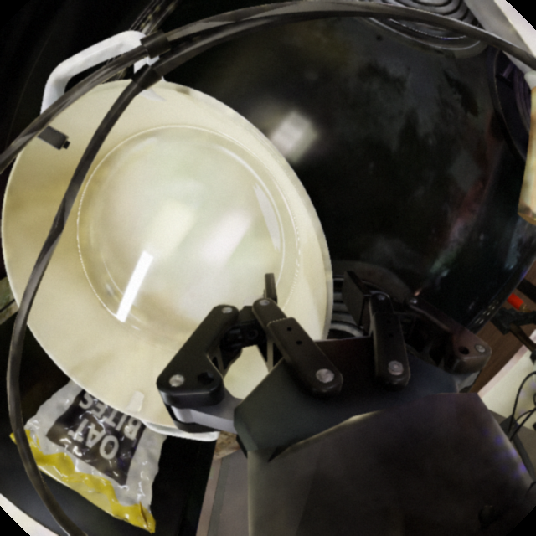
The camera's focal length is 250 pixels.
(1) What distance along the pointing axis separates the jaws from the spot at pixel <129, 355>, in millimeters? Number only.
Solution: 17
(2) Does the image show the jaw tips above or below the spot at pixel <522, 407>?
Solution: Above
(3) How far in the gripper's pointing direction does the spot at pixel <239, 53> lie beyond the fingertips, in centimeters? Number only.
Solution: 6.6
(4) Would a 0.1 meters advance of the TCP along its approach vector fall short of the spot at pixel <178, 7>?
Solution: No
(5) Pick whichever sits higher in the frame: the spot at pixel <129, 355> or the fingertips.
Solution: The fingertips
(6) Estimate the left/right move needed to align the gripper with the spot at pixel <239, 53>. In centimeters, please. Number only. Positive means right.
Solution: -5.2
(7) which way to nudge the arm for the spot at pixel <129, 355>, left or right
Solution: left
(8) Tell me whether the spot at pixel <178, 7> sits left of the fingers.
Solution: Yes
